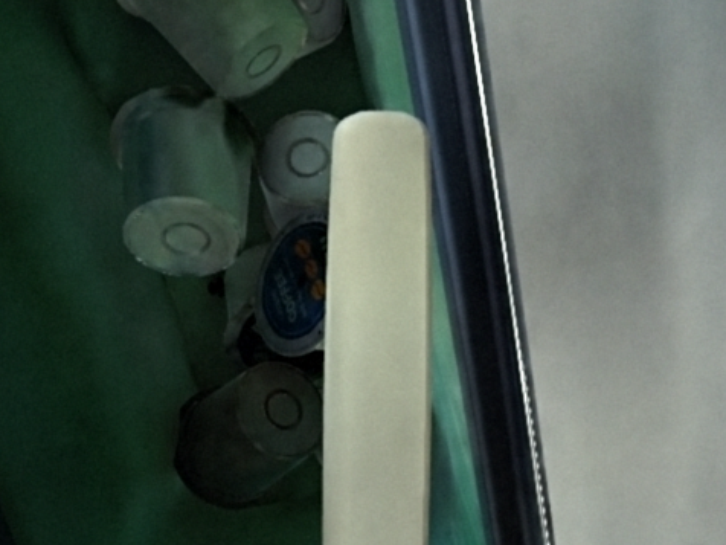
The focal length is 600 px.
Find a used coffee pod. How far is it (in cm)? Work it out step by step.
Location: (162, 130)
Endpoints: (185, 85), (185, 276)
Apparent size = 276 − 85 = 191 px
True size ≈ 6.1 cm
Distance from the camera = focal length × true size / apparent size = 600 × 6.1 / 191 = 19.2 cm
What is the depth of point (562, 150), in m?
0.307
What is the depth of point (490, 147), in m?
0.098
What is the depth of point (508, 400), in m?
0.113
